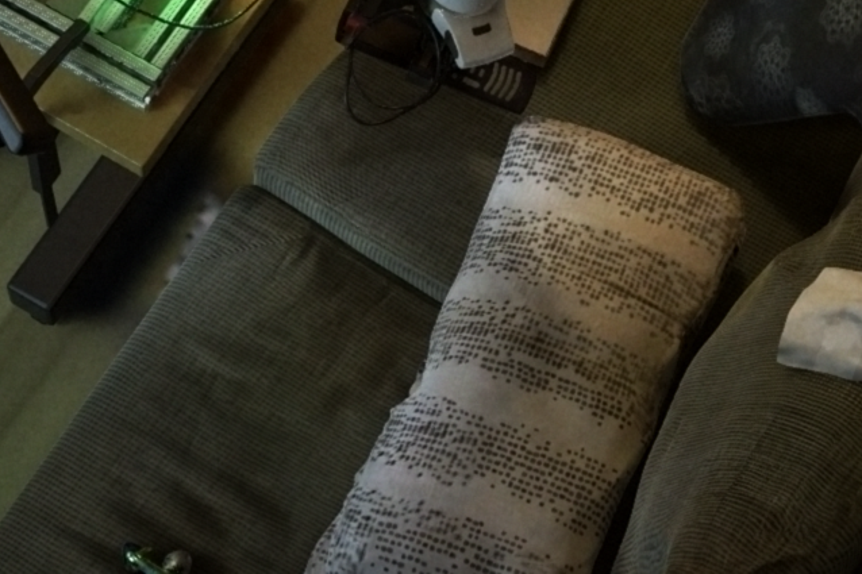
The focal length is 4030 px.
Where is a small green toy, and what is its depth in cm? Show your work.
Pixel: (133, 559)
Opposite edges: (123, 556), (191, 562)
Apparent span = √((191 − 123)² + (562 − 556)²) = 68 px
Real span ≈ 7.3 cm
Depth = focal length × real span ÷ apparent span = 4030 × 7.3 ÷ 68 = 432.6 cm
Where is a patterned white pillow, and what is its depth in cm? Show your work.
Pixel: (499, 457)
Opposite edges: (431, 336), (652, 436)
Apparent span = √((652 − 431)² + (436 − 336)²) = 243 px
Real span ≈ 25.8 cm
Depth = focal length × real span ÷ apparent span = 4030 × 25.8 ÷ 243 = 427.9 cm
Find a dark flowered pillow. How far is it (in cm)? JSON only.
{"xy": [803, 31], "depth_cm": 437.8}
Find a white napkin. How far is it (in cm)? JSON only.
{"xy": [853, 347], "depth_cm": 398.2}
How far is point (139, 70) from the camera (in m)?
4.188
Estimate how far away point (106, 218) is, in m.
4.884
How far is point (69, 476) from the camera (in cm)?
433.8
